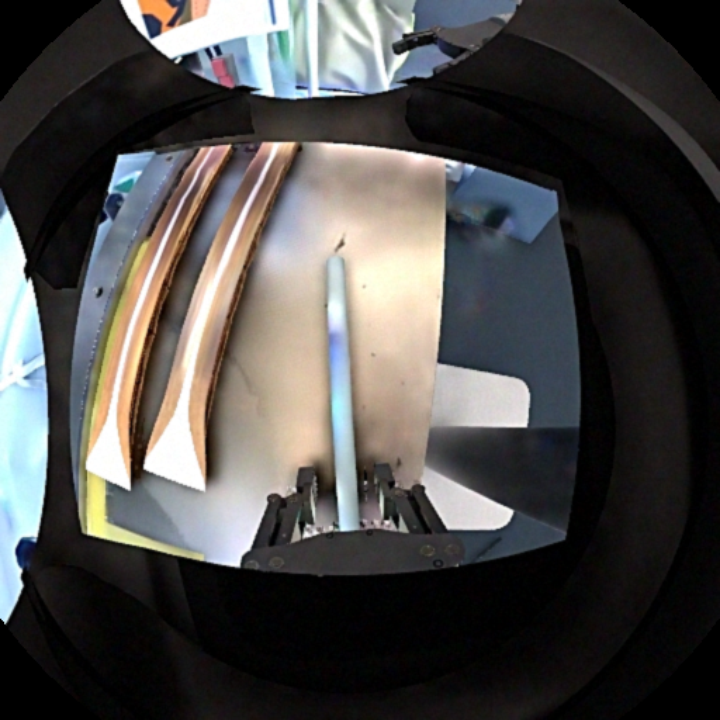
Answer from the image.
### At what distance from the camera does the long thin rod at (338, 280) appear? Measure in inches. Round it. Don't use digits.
Eight inches.

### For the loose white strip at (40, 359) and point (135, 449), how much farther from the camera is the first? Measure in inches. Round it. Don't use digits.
Seven inches.

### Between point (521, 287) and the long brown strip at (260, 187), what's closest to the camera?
The long brown strip at (260, 187).

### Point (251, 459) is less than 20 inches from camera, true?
Yep.

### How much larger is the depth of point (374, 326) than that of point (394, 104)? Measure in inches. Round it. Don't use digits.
Eight inches.

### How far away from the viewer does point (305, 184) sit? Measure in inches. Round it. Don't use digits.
Nine inches.

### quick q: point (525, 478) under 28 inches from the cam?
Yep.

